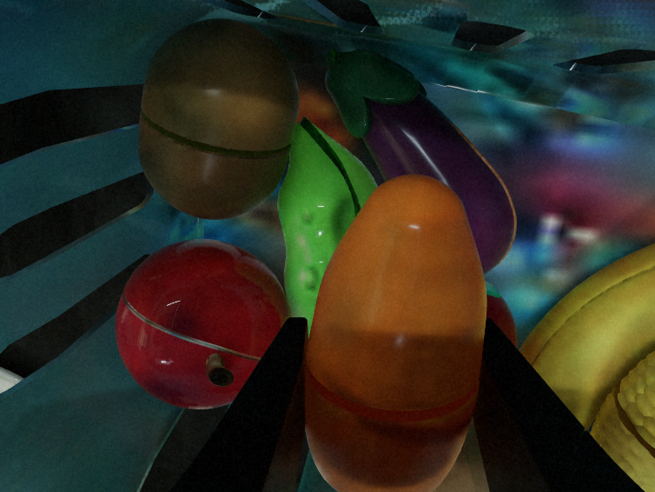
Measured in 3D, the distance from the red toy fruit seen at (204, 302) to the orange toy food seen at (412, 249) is 10cm.
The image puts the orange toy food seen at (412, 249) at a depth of 10cm.
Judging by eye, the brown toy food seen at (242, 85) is 16cm from the camera.
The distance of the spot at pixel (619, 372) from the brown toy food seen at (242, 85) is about 14cm.
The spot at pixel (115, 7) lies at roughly 15cm from the camera.
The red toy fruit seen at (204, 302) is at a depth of 18cm.
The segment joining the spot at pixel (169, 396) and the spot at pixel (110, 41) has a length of 10cm.
